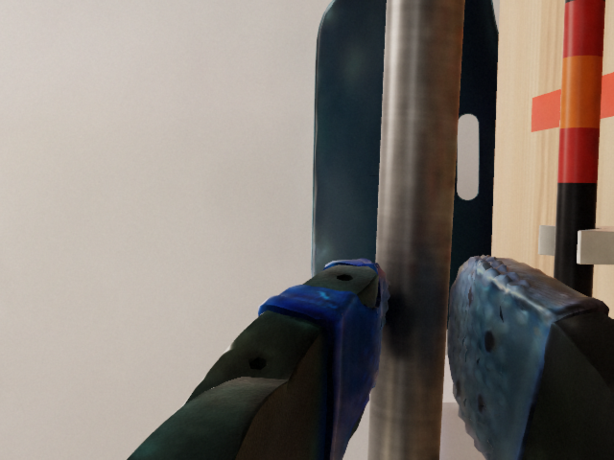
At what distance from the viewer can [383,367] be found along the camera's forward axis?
118 millimetres

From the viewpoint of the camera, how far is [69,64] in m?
1.34

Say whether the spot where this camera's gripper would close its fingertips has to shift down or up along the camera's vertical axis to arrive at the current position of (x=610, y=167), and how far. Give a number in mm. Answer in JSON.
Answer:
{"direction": "up", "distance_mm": 34}

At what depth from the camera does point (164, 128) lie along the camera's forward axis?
4.144 feet

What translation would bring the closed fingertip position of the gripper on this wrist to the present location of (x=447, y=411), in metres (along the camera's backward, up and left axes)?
(-0.213, -0.077, -0.046)

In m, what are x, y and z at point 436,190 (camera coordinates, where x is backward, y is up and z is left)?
(-0.113, 0.006, -0.020)

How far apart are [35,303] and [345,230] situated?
45.5 centimetres

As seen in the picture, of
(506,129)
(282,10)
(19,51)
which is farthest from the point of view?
(282,10)

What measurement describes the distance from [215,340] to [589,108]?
85.6cm

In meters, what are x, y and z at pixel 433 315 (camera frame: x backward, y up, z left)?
(-0.115, -0.013, -0.020)

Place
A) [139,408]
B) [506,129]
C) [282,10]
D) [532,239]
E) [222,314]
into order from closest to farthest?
[532,239] → [506,129] → [139,408] → [222,314] → [282,10]

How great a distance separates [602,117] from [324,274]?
0.28 m

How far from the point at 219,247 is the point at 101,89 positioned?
0.40 metres

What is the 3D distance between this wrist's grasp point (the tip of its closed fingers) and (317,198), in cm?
86.6

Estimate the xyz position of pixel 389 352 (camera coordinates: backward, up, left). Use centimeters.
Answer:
(-11.7, -1.9, -1.3)

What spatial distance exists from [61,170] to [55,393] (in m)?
0.39

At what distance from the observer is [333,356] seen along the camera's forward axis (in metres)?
0.09

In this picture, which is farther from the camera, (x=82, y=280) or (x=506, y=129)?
(x=82, y=280)

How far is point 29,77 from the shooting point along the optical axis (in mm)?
1310

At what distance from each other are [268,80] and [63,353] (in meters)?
0.62

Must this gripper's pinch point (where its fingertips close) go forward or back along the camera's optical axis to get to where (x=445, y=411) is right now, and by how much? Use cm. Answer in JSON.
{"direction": "forward", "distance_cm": 21.3}

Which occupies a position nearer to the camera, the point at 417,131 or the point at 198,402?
the point at 198,402

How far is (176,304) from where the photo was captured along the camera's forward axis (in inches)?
41.79

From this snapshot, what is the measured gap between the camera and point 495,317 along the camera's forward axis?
0.314 ft

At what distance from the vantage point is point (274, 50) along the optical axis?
4.619ft

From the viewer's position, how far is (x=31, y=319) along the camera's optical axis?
102.8 cm
